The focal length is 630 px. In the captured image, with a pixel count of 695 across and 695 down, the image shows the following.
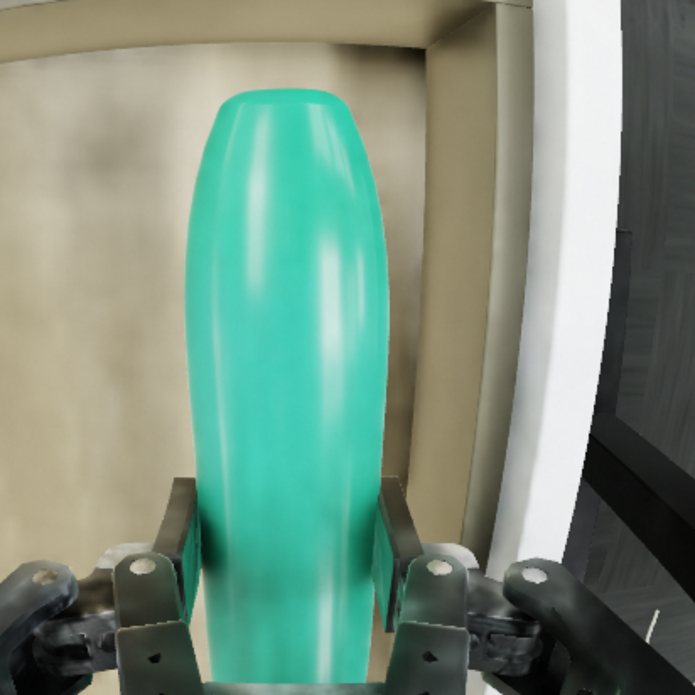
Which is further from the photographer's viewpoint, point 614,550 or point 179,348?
point 614,550

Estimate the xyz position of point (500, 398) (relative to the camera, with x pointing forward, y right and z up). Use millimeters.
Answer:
(201, 50, -16)

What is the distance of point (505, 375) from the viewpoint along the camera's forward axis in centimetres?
19.9

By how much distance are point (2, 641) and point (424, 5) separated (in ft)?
0.648

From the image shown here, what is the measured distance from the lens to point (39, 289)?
249mm

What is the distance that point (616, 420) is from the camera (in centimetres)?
84.5

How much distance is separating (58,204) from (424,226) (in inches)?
6.07

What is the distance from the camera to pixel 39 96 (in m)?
0.227

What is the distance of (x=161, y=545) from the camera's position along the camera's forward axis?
4.80 inches

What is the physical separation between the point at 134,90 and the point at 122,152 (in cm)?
2.7

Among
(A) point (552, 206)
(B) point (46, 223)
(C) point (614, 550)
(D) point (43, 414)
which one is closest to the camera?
(A) point (552, 206)

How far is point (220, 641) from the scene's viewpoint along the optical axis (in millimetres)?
150

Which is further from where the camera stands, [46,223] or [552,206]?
[46,223]

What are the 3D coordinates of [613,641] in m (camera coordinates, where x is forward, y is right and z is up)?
(0.093, 0.046, -0.049)

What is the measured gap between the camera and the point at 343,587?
14.6cm

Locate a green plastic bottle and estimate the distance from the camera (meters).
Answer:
(321,356), 0.129 meters

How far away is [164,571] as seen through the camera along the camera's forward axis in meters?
0.110

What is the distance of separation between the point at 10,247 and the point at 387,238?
0.529 feet
